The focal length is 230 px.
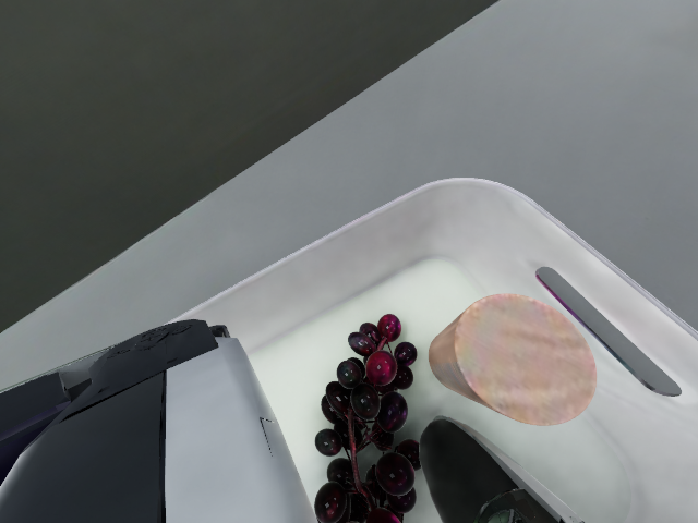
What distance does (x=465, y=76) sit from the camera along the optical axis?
0.313 metres

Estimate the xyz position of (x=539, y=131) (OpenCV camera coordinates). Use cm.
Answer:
(20.9, -14.3, 24.9)

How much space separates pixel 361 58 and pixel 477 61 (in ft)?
0.862

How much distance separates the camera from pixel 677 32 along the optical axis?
0.874 feet

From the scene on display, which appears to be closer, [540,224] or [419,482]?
[540,224]

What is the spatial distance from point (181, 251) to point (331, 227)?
197 mm

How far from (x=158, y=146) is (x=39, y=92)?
11.7 centimetres

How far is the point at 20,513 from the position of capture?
0.55 inches

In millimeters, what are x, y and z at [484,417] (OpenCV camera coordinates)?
(94, 108, 157)

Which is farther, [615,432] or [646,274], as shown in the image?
[646,274]

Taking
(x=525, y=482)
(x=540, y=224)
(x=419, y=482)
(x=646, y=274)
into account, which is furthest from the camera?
(x=646, y=274)

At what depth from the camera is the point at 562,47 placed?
0.972 ft

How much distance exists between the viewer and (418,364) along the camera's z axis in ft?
0.588

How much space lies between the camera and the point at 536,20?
33.1 centimetres

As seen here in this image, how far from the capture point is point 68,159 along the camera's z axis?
322mm

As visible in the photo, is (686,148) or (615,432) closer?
(615,432)

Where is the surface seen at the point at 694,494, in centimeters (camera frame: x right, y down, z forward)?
(16.2, 10.9, 10.7)

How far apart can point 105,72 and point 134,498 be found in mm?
483

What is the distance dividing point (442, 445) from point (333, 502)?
80mm

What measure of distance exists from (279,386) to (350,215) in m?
0.181

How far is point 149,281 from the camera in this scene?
10.95 inches

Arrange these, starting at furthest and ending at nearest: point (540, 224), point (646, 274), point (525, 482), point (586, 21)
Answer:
point (586, 21), point (646, 274), point (540, 224), point (525, 482)

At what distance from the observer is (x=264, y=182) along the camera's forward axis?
0.309 meters
